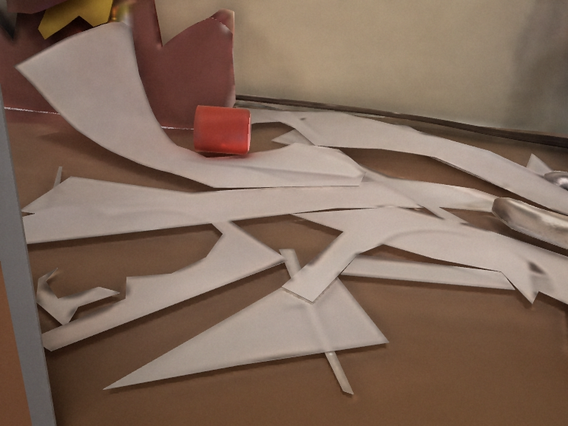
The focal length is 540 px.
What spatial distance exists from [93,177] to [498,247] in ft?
0.47

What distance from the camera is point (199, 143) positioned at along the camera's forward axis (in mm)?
214

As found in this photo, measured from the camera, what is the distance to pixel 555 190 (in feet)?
0.68

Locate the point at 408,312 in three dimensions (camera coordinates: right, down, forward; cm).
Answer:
(3.3, 2.6, 14.1)

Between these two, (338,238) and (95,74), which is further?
(95,74)

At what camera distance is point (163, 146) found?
21.7 cm

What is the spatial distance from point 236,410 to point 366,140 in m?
0.15

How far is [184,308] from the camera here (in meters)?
0.14

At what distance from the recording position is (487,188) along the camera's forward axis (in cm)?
22.0

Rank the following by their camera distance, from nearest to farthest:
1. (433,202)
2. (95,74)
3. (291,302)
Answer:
(291,302) → (433,202) → (95,74)

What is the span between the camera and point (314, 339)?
126 millimetres

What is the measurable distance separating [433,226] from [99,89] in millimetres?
148

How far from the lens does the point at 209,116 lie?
212 millimetres

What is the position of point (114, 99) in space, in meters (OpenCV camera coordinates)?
(-0.072, -0.048, 0.228)

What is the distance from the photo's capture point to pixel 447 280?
0.15 meters

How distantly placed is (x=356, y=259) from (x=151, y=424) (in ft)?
0.25
